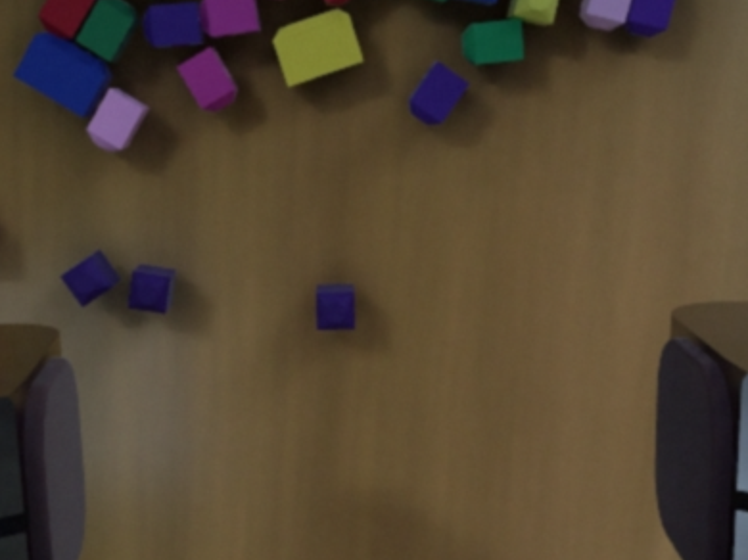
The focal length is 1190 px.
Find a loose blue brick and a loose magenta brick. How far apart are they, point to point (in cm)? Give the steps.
Loose blue brick: pixel (52, 58), depth ~ 24.0 cm
Loose magenta brick: pixel (234, 8), depth ~ 23.8 cm
Gap across the image ~ 3.8 cm
Depth gap = 24.0 - 23.8 = 0.2 cm
Distance = sqrt(gap across the image**2 + depth gap**2) = sqrt(3.8**2 + 0.2**2) = 3.8 cm
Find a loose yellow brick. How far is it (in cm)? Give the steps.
Pixel: (309, 37)
Opposite edges: (278, 59), (354, 33)
Span in the image = sqrt((354 - 278)**2 + (59 - 33)**2) = 80 px
Actual span ~ 1.6 cm
Depth = focal length * actual span / span in the image = 1190 * 1.6 / 80 = 23.8 cm
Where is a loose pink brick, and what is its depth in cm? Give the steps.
Pixel: (110, 117)
Opposite edges: (101, 147), (130, 97)
Span in the image = sqrt((130 - 101)**2 + (147 - 97)**2) = 58 px
Actual span ~ 1.2 cm
Depth = focal length * actual span / span in the image = 1190 * 1.2 / 58 = 24.6 cm
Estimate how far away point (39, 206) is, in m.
0.256
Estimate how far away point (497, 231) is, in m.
0.256
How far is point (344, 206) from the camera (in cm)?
25.5
